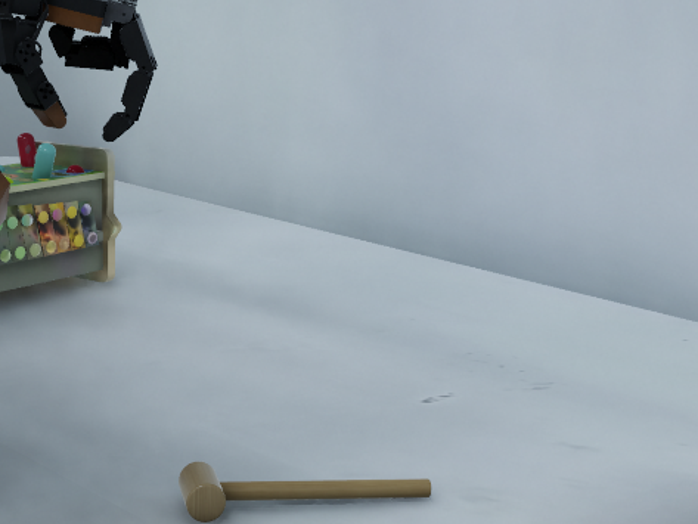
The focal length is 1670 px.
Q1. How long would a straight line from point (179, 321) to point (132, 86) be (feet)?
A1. 1

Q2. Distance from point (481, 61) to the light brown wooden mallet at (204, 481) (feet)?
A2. 3

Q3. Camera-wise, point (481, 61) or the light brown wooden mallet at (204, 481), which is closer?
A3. light brown wooden mallet at (204, 481)

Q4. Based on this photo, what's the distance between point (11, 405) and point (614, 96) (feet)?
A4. 2

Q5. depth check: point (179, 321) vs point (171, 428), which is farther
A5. point (179, 321)

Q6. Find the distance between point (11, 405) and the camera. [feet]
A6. 4

